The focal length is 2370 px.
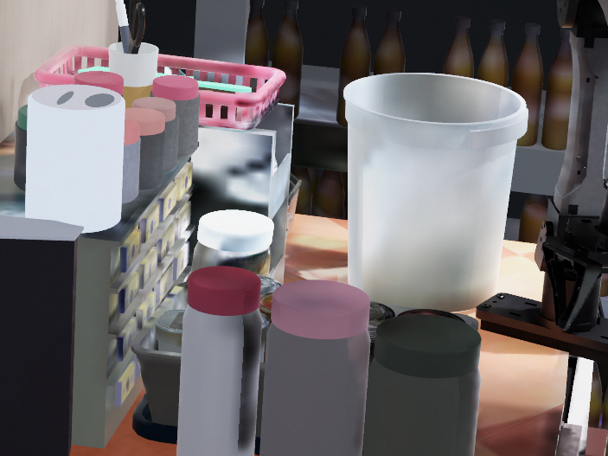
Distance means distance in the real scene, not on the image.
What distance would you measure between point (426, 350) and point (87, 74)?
20.94 inches

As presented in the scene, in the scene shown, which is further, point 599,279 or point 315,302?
point 599,279

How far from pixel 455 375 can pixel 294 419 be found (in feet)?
0.504

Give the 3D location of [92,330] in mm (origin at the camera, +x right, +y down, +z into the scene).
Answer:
(-199, 96, 2237)

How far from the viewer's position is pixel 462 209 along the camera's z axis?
8.587 ft

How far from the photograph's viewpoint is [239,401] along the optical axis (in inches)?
85.66

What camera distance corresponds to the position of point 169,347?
7.639ft

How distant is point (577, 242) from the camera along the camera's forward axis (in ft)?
7.402

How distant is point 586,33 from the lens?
245.3cm

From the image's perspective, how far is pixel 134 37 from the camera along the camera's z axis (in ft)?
7.986

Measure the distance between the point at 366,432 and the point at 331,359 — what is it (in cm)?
8.5

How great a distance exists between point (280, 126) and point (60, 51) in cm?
25.8

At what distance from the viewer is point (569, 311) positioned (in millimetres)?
2260

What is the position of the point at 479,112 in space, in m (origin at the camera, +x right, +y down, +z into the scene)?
(0.204, -0.133, 2.750)

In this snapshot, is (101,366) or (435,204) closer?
(101,366)

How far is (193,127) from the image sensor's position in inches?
96.71

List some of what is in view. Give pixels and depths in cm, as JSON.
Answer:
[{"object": "pink basket", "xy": [248, 108], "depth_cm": 250.5}, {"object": "large white container", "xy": [403, 167], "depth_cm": 260.1}, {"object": "jar", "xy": [329, 419], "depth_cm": 214.1}]

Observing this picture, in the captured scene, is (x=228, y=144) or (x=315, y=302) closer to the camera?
(x=315, y=302)
